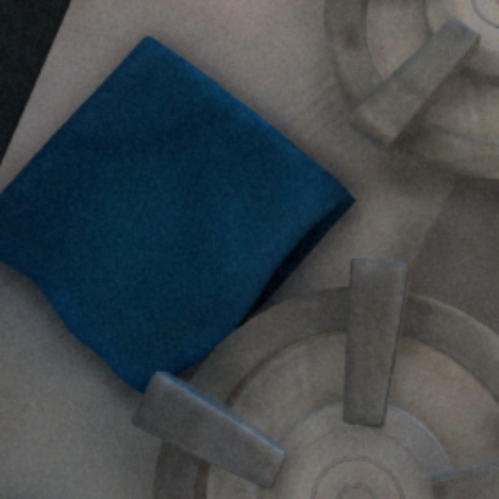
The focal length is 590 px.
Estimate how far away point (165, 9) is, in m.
0.237
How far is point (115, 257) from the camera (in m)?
0.207
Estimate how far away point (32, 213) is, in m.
0.217
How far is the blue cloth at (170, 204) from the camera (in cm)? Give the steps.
Physical size ≈ 9.9 cm
Endpoints: (65, 323), (254, 111)
Apparent size = √((254 − 65)² + (323 − 111)²) = 284 px
Depth = focal length × physical size / apparent size = 590 × 9.9 / 284 = 20.6 cm
